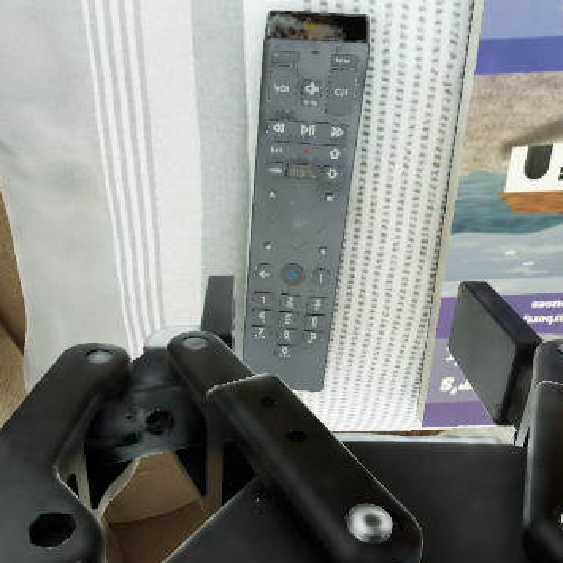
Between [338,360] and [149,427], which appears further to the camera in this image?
[338,360]

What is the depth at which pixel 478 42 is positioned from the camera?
254mm

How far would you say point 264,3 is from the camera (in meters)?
0.264

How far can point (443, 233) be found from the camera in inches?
11.72

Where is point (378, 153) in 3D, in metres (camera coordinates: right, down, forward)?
(0.044, -0.059, 0.284)

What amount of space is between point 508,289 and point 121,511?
48.0 cm

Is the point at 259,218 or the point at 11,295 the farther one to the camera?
the point at 11,295

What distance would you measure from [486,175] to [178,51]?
5.87 inches

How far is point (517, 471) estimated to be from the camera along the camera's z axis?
9.2 centimetres

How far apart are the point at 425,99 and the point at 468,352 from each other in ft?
0.513

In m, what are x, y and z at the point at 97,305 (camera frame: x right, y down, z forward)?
(-0.109, 0.014, 0.341)

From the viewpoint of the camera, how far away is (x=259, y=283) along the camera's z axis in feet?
0.965

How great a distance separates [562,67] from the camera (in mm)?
260

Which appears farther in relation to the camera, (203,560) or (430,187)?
(430,187)

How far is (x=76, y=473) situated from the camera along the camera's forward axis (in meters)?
0.094

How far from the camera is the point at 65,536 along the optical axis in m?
0.074
